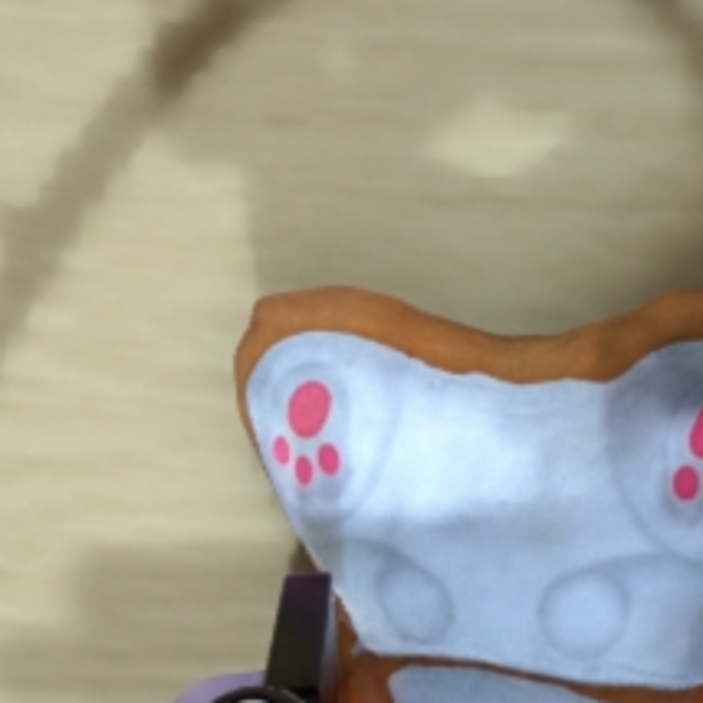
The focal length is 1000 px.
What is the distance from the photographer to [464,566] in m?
0.15

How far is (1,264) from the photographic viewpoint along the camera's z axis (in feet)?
0.72

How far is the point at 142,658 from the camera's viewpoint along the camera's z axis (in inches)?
9.23

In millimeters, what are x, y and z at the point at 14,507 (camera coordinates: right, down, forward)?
(-77, 37, 232)

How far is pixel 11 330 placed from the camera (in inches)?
8.78

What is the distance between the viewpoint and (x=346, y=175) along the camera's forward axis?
0.666 ft

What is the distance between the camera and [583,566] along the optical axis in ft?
0.47

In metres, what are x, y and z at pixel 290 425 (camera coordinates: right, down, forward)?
(-0.010, 0.013, 0.170)

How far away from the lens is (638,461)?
0.473ft

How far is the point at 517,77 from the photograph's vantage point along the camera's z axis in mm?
194

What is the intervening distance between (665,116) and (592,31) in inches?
0.78

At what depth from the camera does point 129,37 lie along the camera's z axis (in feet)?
0.68

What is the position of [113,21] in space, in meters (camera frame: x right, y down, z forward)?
(-0.044, -0.060, 0.206)
